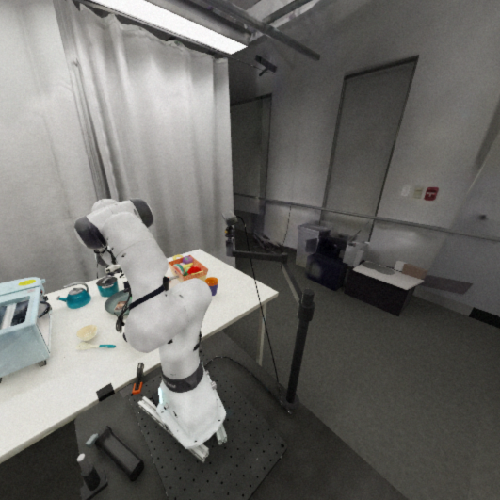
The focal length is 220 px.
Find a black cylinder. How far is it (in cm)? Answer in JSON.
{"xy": [126, 459], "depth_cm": 57.1}
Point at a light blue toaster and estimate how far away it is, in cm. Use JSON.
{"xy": [22, 335], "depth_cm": 79.0}
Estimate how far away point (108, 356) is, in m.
0.91
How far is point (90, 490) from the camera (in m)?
0.53
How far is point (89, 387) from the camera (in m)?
0.79
